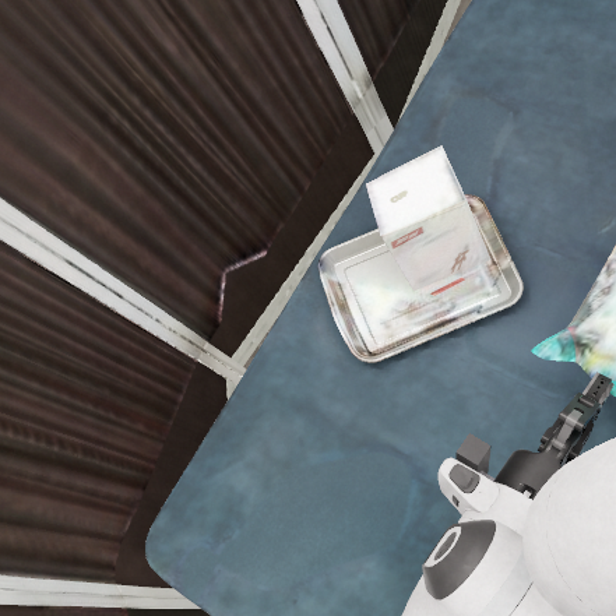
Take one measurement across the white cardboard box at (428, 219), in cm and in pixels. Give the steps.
Real size ≈ 11.1 cm
Edge pixels: (384, 240), (467, 202)
Apparent size = √((467 - 384)² + (240 - 202)²) = 91 px
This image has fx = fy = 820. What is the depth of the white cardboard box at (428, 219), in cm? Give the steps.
Distance = focal length · real size / apparent size = 820 · 11.1 / 91 = 100.0 cm
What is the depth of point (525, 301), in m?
1.12
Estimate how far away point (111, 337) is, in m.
1.50
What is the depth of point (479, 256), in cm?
113.7
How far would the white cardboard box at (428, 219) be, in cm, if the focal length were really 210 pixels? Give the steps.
Distance = focal length · real size / apparent size = 210 · 11.1 / 91 = 25.6 cm
